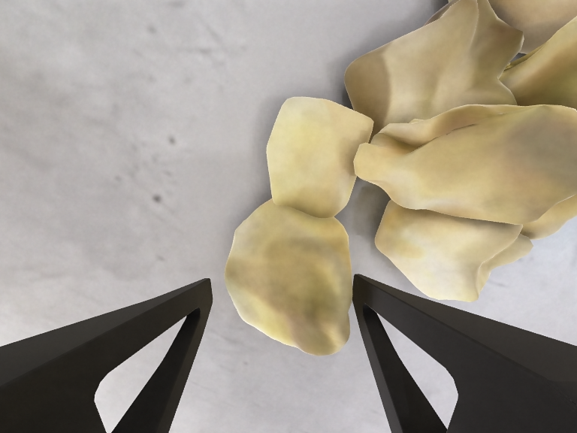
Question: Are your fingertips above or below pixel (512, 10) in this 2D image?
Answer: below

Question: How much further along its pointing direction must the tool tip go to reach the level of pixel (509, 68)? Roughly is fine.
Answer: around 0.01 meters

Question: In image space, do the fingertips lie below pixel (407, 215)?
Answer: yes

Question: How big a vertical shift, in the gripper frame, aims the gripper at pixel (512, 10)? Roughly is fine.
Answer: up: 0.12 meters

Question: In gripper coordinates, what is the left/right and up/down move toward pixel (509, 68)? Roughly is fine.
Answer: right: 0.09 meters; up: 0.10 meters

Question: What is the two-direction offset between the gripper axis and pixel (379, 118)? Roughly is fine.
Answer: right: 0.04 meters; up: 0.08 meters

